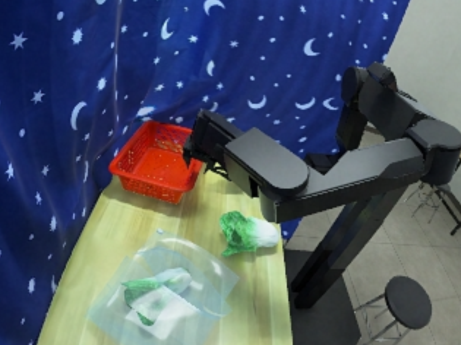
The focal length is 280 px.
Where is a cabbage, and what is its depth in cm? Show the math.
Pixel: (243, 230)
Edges: (225, 234), (275, 227)
Size in the image = sqrt((275 - 225)**2 + (234 - 227)**2) = 50 px
True size ~ 14.7 cm
Distance = focal length * true size / size in the image = 280 * 14.7 / 50 = 82.3 cm
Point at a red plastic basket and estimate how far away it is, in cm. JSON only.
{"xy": [157, 184], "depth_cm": 77.6}
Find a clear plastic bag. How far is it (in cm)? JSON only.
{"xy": [205, 294], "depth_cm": 64.5}
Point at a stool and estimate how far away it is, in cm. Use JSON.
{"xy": [413, 306], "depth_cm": 117.1}
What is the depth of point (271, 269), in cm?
79.4
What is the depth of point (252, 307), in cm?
68.4
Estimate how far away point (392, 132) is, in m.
0.624
